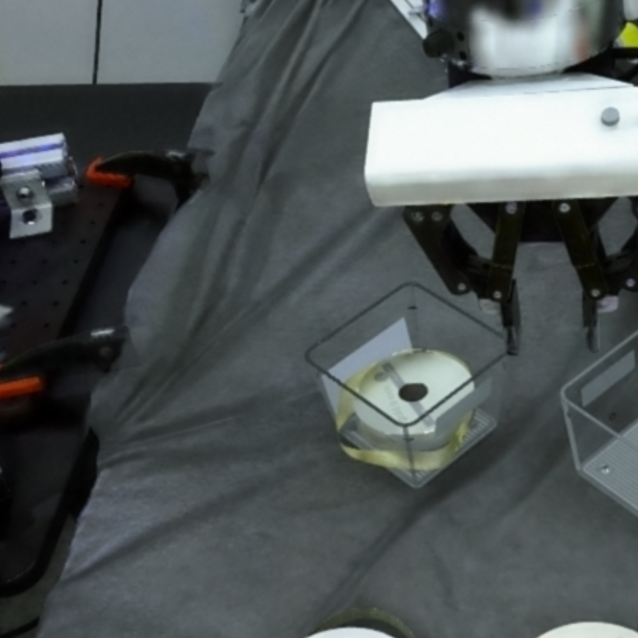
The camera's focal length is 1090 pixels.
Question: Using depth, how far is the clear bin at 399,314 from the surface at 369,486?
Answer: 121 mm.

Question: Using depth, how far is the surface at 94,13 from the surface at 534,160?
Answer: 1288 mm.

Question: Using depth, how far is the surface at 351,16 from the surface at 339,543?
Answer: 688 mm.

Question: Using depth, how far is the surface at 308,550 from the surface at 299,520?
Answer: 23 mm.

Question: Which is further off, the surface at 351,16 or the clear bin at 399,314?
Answer: The surface at 351,16.

Question: In this image, which is closer: the surface at 299,520 or the surface at 94,13?
Answer: The surface at 299,520.

